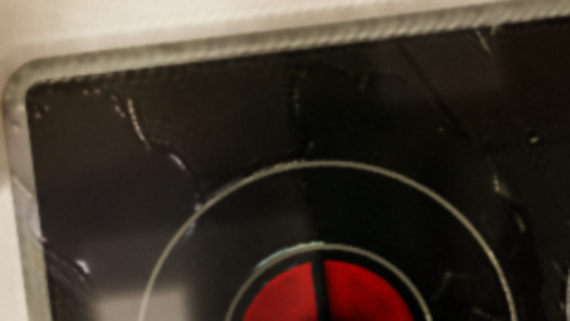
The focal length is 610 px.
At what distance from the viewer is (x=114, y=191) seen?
176 mm

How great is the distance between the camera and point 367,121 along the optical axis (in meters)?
0.170

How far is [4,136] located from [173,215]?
5.3 cm

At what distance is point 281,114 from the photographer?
0.562ft

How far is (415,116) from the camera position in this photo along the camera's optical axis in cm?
16.9

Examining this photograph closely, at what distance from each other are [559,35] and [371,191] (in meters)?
0.068

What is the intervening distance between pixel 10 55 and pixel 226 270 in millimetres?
87

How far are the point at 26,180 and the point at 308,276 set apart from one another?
8.4 cm

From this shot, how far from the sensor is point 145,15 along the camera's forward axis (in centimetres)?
17.6

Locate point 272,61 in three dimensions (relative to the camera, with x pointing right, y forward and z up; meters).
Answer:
(-0.004, 0.170, 0.028)

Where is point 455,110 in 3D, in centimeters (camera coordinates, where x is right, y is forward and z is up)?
(4.8, 16.8, 1.4)

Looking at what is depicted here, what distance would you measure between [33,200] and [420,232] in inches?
4.30

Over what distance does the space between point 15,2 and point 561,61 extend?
156 mm

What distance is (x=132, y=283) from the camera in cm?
17.8

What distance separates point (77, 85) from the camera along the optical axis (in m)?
0.174

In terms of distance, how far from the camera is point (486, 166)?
16.9cm

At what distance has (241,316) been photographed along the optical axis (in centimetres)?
17.7

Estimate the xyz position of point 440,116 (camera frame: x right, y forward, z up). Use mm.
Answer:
(44, 169, 12)
